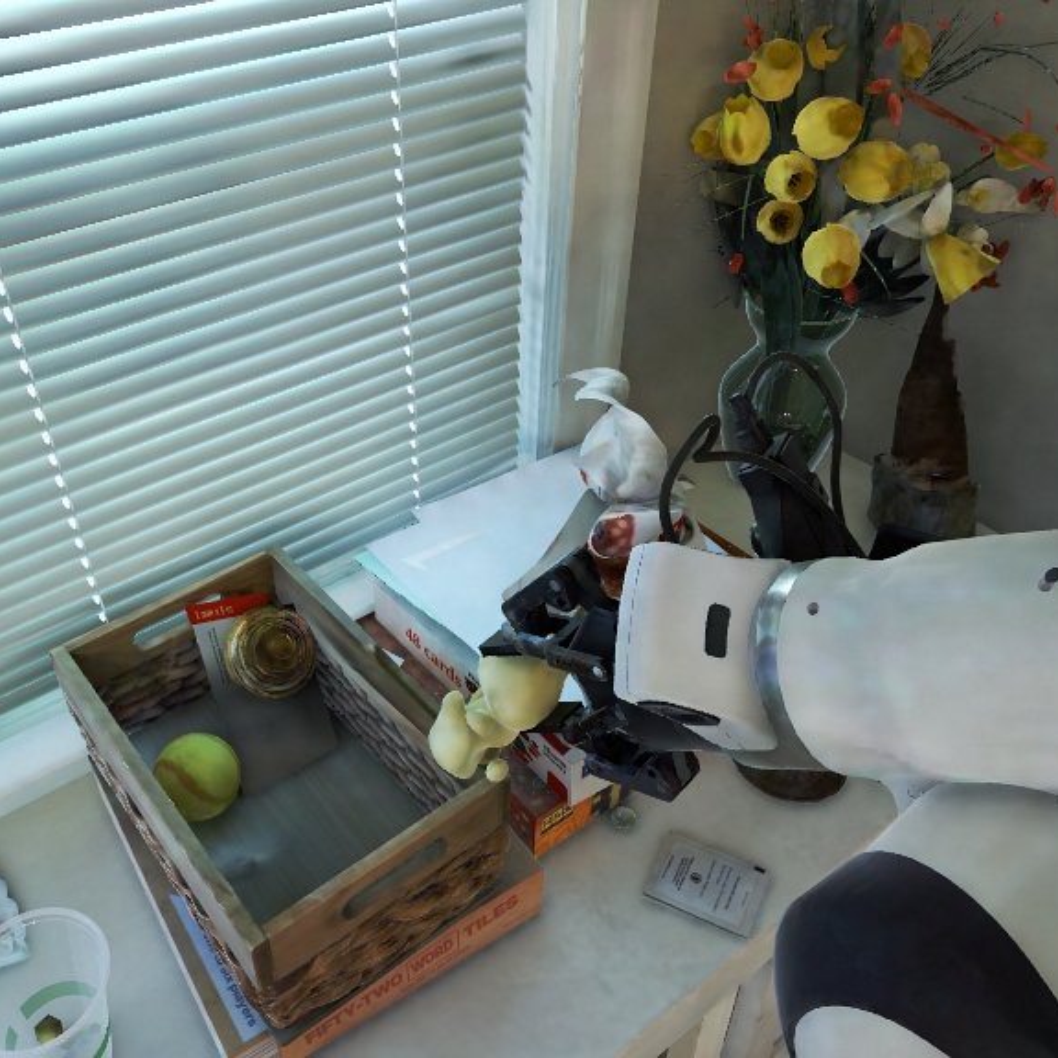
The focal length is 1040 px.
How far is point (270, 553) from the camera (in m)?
0.842
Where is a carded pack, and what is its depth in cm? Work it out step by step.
Pixel: (269, 708)
Edges: (241, 597), (296, 769)
Apparent size = √((296 - 241)² + (769 - 597)²) = 181 px
True size ≈ 14.1 cm
Depth = focal length × true size / apparent size = 1040 × 14.1 / 181 = 81.0 cm
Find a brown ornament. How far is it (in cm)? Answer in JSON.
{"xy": [930, 469], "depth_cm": 104.9}
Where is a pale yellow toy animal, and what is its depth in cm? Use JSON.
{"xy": [458, 744], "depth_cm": 59.1}
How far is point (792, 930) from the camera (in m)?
0.344
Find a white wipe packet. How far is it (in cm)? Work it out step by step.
Pixel: (726, 880)
Edges: (655, 863), (759, 905)
Apparent size = √((759 - 655)² + (905 - 863)²) = 112 px
True size ≈ 8.1 cm
Depth = focal length × true size / apparent size = 1040 × 8.1 / 112 = 75.2 cm
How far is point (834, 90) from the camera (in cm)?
88.1
